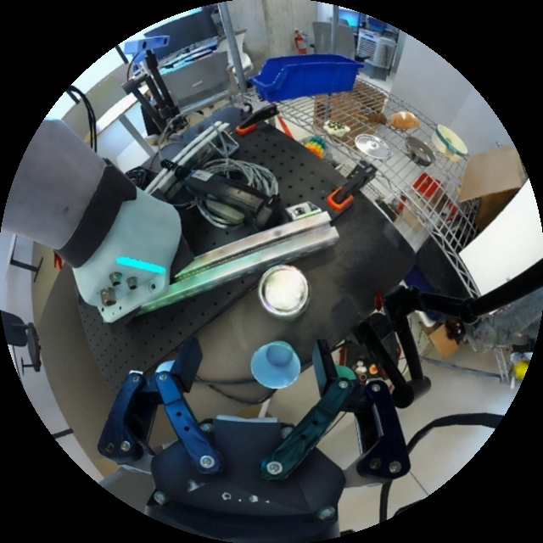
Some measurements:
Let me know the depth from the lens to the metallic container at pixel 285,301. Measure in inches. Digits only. 7.6
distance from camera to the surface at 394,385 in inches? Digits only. 5.7
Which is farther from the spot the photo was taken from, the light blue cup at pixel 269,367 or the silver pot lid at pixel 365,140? silver pot lid
